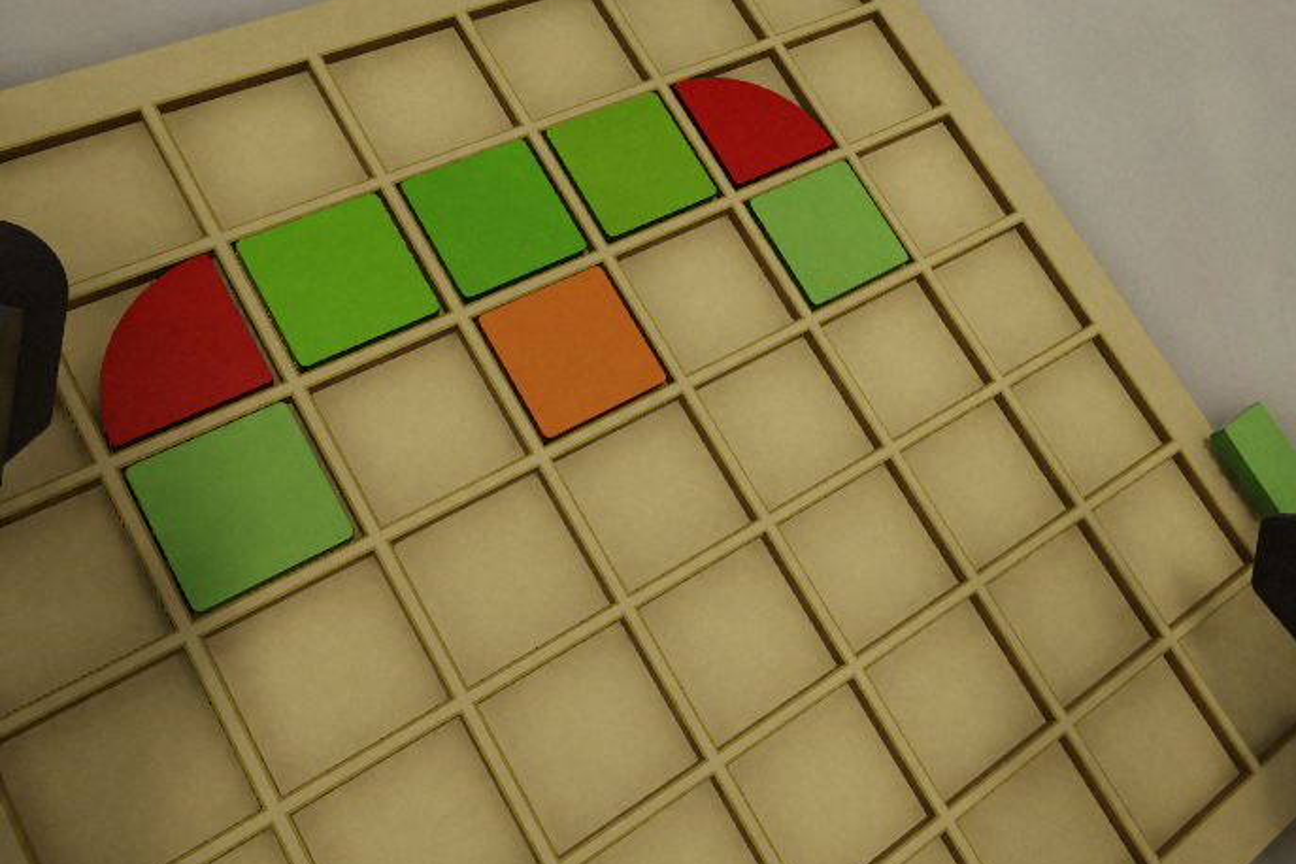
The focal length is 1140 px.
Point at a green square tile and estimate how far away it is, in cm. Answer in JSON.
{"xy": [1247, 457], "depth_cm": 22.9}
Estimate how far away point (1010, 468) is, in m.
0.221
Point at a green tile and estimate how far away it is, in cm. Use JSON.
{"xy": [229, 481], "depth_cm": 17.4}
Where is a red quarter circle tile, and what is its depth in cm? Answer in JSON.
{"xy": [178, 332], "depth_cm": 18.0}
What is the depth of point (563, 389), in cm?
19.5
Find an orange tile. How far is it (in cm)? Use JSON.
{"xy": [580, 332], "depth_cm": 20.0}
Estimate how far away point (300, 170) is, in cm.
20.0
